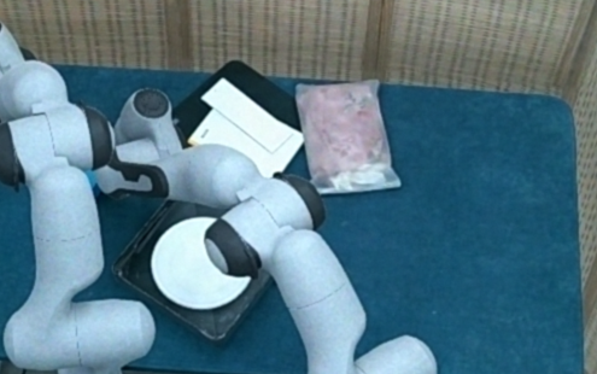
Could you check if the spot at pixel (587, 298) is closer to the camera than 4 m? -> Yes
Could you check if the thin white rectangle seen at (234, 104) is closer to the camera than 5 m? -> Yes
Could you check if the pinkish plastic bag seen at (355, 146) is closer to the camera than 1 m? -> No
Could you check if the spot at pixel (63, 71) is closer to the camera than 7.3 m? -> Yes
Could you check if the spot at pixel (390, 278) is closer to the camera than 7 m? -> Yes
